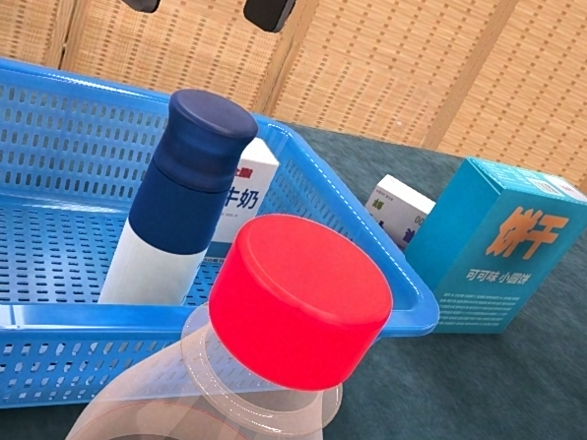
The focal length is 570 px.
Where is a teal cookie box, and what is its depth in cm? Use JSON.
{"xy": [475, 267], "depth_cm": 49.2}
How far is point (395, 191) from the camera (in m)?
0.560
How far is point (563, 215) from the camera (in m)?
0.493
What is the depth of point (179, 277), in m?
0.318
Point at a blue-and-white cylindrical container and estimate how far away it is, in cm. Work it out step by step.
Pixel: (149, 240)
Edges: (123, 228), (202, 260)
Apparent span = sqrt((202 - 123)^2 + (260 - 228)^2) = 85 px
Physical span ≈ 4.8 cm
Depth = focal length * physical span / apparent span = 570 * 4.8 / 85 = 32.2 cm
